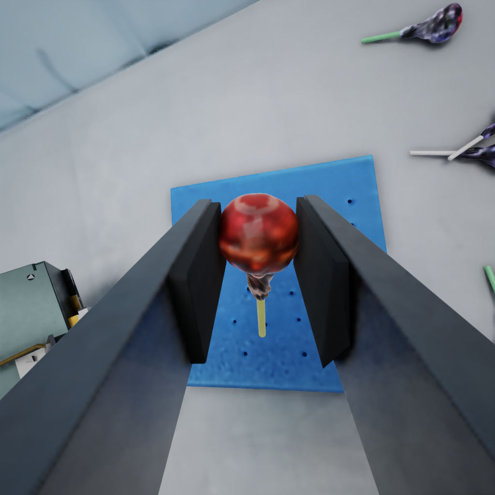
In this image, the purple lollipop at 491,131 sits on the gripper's right.
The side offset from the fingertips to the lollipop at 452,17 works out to 0.16 m right.
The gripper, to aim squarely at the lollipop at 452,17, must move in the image up.
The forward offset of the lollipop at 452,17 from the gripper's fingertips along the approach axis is 0.18 m.
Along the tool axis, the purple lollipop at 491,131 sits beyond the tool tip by 0.13 m.
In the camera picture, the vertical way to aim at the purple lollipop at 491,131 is up.
